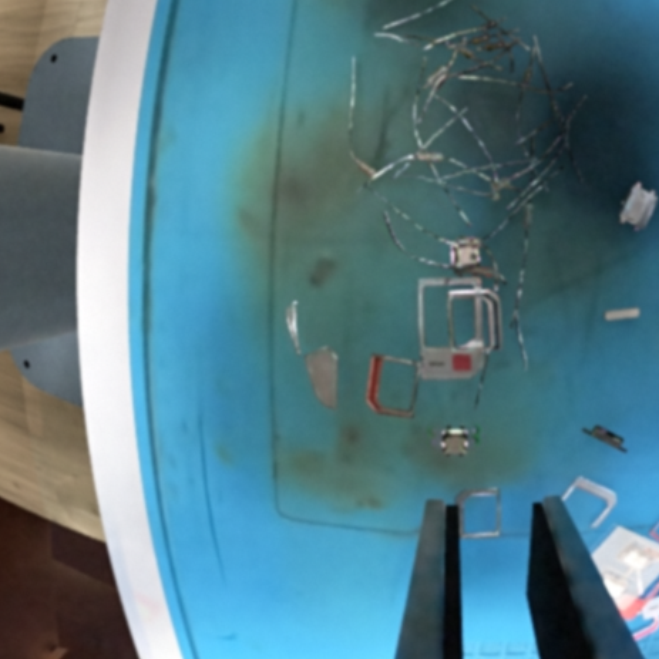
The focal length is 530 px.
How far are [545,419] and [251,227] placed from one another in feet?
0.288

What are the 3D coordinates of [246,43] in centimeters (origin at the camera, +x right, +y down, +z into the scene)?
(-2.4, -7.1, 12.2)

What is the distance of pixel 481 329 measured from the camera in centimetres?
12.2

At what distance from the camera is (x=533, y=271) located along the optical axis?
4.68 inches

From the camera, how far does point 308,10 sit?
11.7 cm

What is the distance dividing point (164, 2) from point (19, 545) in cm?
139.1

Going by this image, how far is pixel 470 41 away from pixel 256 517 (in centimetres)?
13.9

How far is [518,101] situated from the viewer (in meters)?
0.107

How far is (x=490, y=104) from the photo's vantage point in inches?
4.42

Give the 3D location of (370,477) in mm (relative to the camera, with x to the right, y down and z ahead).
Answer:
(9, 40, 140)

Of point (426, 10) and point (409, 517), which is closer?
point (426, 10)

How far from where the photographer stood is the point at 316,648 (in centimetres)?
15.9

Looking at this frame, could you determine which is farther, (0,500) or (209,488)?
(0,500)

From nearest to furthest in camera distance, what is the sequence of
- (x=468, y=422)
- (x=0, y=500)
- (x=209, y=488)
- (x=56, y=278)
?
(x=468, y=422) → (x=209, y=488) → (x=56, y=278) → (x=0, y=500)

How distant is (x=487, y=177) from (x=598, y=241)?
32 millimetres

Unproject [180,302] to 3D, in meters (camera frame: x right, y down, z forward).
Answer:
(-0.040, -0.006, 0.140)

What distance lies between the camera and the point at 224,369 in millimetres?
141

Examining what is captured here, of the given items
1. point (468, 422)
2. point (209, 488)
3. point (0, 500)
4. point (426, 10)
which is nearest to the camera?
point (426, 10)

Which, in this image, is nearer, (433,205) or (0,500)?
(433,205)

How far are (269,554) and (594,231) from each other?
128 millimetres

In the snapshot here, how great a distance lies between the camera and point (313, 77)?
0.120 m

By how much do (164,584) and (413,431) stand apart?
0.332ft

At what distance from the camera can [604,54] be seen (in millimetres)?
103
